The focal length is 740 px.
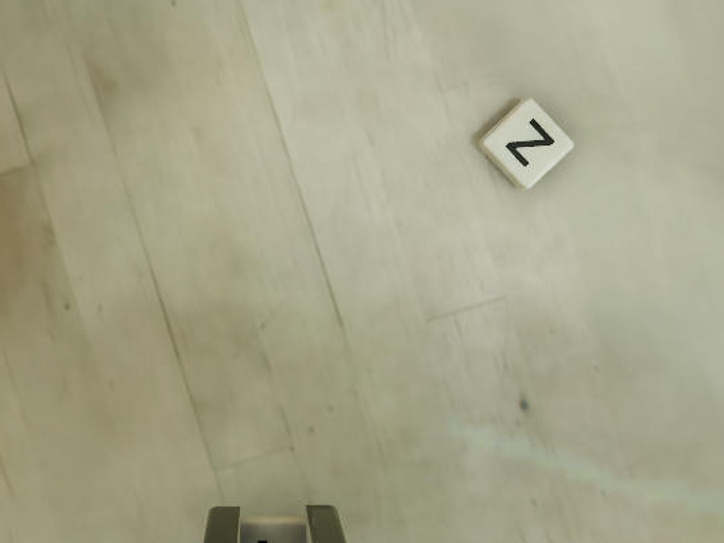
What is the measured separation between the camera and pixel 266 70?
206 millimetres

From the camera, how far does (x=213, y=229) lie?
0.205 m

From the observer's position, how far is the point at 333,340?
0.212 meters

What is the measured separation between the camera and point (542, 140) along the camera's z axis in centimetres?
21.3

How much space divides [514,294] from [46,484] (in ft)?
0.468

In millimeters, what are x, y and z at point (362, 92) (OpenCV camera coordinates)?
(-1, -51, 210)

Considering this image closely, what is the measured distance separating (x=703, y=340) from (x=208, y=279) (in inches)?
5.59

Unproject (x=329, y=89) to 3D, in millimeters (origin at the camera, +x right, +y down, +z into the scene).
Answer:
(-10, -52, 208)

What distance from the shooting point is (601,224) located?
221 mm

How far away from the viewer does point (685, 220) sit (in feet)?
0.736

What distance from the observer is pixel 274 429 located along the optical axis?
0.690ft

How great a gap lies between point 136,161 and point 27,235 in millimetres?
37

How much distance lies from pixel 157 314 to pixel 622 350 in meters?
0.133

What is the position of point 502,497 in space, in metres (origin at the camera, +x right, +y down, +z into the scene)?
(0.038, 0.064, 0.220)

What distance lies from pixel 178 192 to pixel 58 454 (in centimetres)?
8.1

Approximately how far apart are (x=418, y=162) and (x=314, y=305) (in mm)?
50

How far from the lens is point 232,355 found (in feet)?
0.681

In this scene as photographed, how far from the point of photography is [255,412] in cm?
20.9
